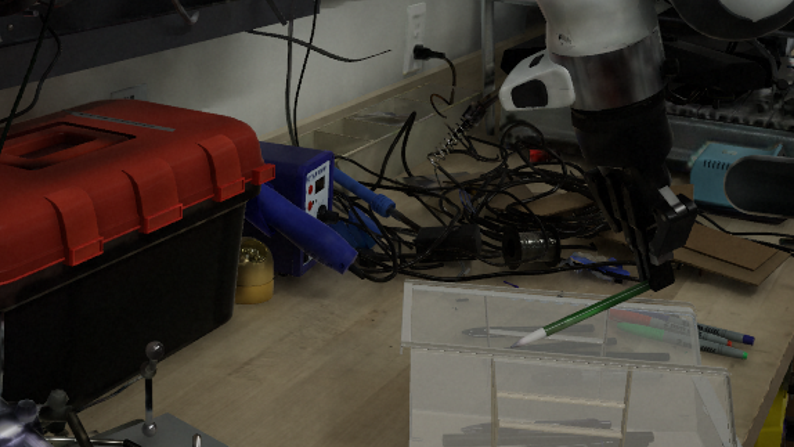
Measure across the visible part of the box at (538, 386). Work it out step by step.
Real size ~ 25.8 cm
Endpoints: (411, 375), (733, 404)
Size in pixels = sqrt((733 - 411)**2 + (404 - 375)**2) = 323 px
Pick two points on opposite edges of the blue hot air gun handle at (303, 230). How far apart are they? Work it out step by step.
Real size ~ 14.3 cm
Endpoints: (260, 199), (363, 273)
Size in pixels = sqrt((363 - 260)**2 + (273 - 199)**2) = 127 px
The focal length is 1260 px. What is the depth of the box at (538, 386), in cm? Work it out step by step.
Distance from the camera = focal length * real size / size in pixels = 1260 * 25.8 / 323 = 100.6 cm
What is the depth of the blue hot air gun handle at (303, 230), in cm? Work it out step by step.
Distance from the camera = focal length * real size / size in pixels = 1260 * 14.3 / 127 = 141.9 cm
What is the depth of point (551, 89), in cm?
100.2
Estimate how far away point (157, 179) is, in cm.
116.3
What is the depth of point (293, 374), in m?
1.244
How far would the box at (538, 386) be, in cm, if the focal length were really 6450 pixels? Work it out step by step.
Distance from the camera = focal length * real size / size in pixels = 6450 * 25.8 / 323 = 515.2 cm
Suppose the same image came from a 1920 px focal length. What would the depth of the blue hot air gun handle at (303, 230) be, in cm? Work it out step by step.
Distance from the camera = focal length * real size / size in pixels = 1920 * 14.3 / 127 = 216.2 cm
